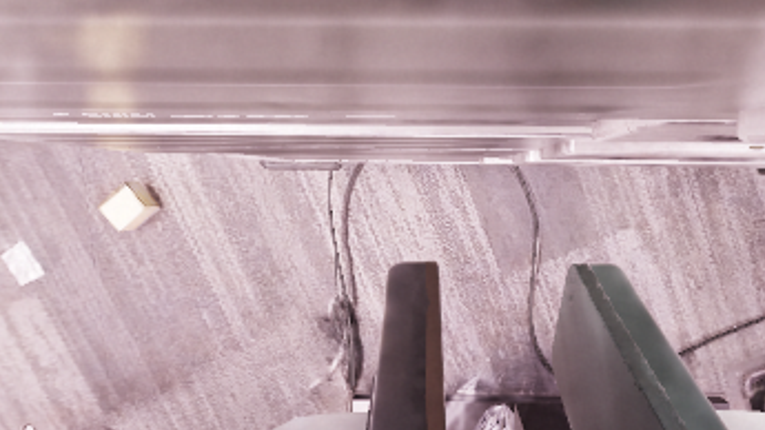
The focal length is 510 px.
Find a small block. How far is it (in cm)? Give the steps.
Location: (131, 198)
Opposite edges: (111, 221), (146, 190)
Size in pixels = sqrt((146 - 111)**2 + (221 - 190)**2) = 47 px
Actual size ~ 7.2 cm
Depth = focal length * actual size / size in pixels = 510 * 7.2 / 47 = 78.1 cm
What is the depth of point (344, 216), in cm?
83.9
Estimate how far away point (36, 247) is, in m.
0.860
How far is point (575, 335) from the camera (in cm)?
7.1
